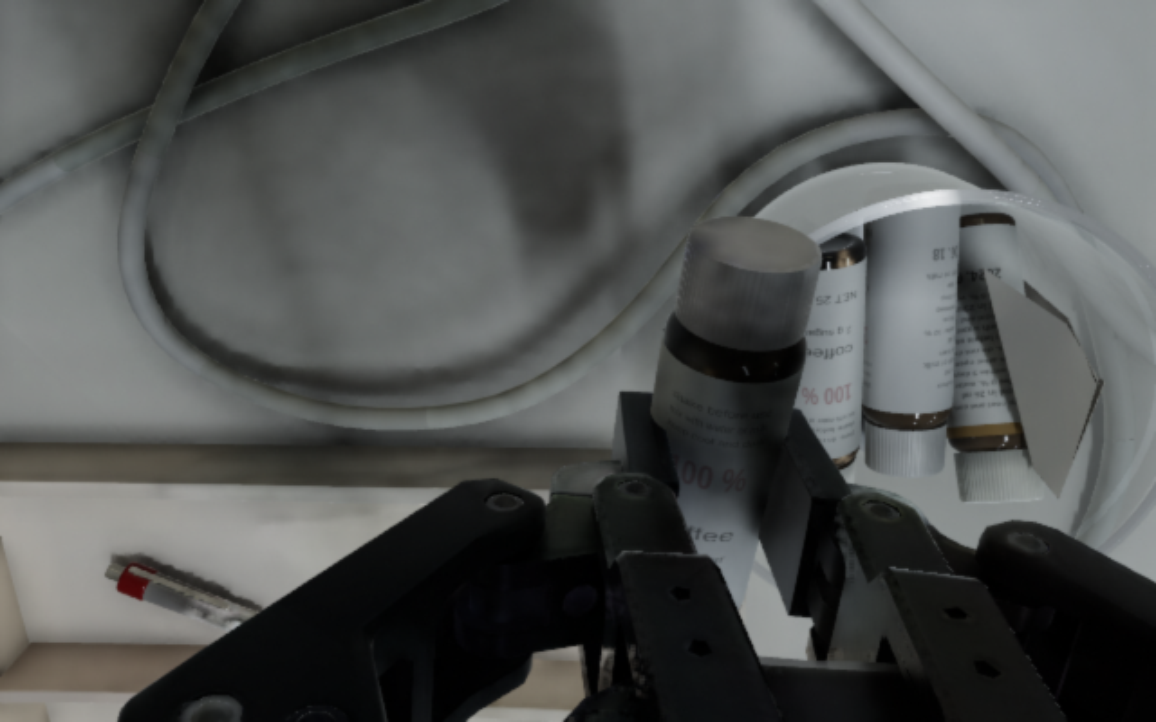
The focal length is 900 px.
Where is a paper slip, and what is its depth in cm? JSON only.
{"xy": [1062, 372], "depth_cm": 23.0}
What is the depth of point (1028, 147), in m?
0.245
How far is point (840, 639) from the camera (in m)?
0.119
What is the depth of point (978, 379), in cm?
23.9
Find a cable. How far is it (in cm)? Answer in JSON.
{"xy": [318, 51], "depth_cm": 25.0}
